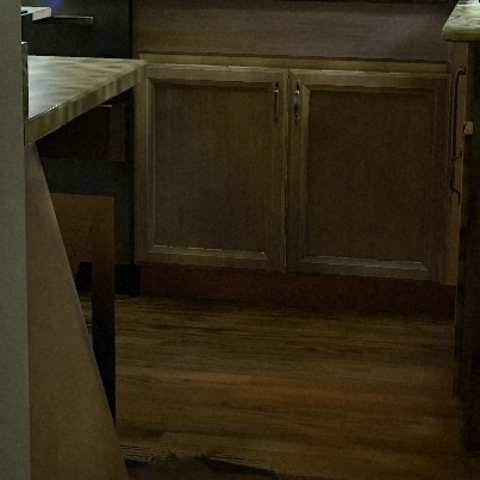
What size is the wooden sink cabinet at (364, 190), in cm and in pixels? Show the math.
True size: about 56.8 cm
Edge pixels: (361, 278), (369, 71)
Apparent size = sqrt((369 - 361)^2 + (278 - 71)^2) = 207 px
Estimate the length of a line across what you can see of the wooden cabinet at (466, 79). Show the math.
True size: about 15.7 cm
Edge pixels: (464, 121), (468, 45)
Apparent size = sqrt((468 - 464)^2 + (121 - 45)^2) = 76 px
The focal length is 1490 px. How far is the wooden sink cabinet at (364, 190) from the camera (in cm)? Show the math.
Depth = focal length * true size / apparent size = 1490 * 56.8 / 207 = 408.9 cm
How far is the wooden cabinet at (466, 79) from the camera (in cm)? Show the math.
Depth = focal length * true size / apparent size = 1490 * 15.7 / 76 = 307.8 cm
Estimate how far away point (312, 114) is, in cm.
402.3
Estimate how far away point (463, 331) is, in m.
3.15
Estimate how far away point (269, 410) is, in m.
3.44
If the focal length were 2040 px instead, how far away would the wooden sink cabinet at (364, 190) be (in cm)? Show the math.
Depth = focal length * true size / apparent size = 2040 * 56.8 / 207 = 559.8 cm
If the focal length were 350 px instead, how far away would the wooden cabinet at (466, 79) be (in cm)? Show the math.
Depth = focal length * true size / apparent size = 350 * 15.7 / 76 = 72.3 cm
